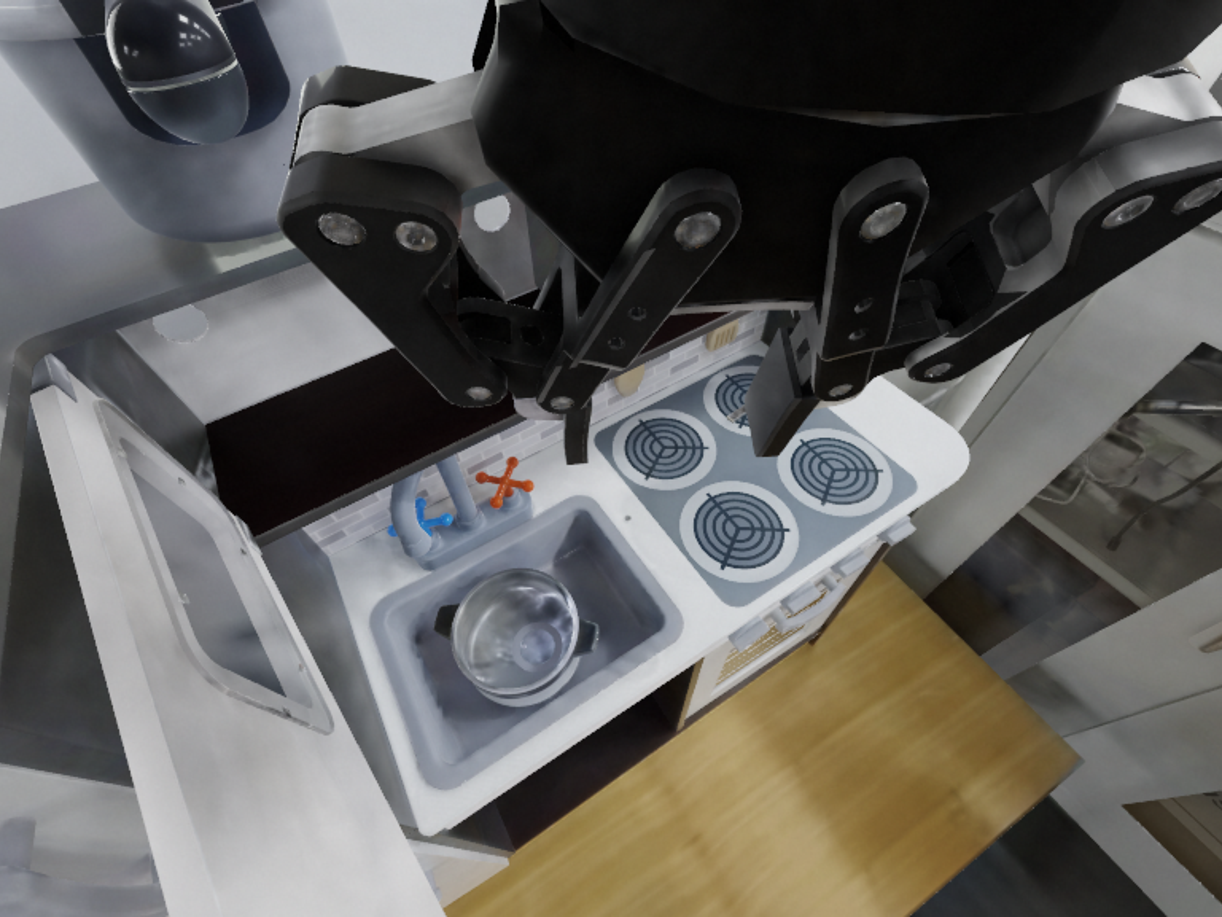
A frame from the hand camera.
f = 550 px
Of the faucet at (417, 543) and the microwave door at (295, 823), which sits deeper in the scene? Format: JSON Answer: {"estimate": "faucet"}
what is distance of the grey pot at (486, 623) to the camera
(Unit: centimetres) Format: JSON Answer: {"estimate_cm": 58.3}
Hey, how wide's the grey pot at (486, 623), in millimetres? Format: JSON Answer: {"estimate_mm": 120}
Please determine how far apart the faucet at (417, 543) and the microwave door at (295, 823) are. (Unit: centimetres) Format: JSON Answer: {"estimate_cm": 28.0}
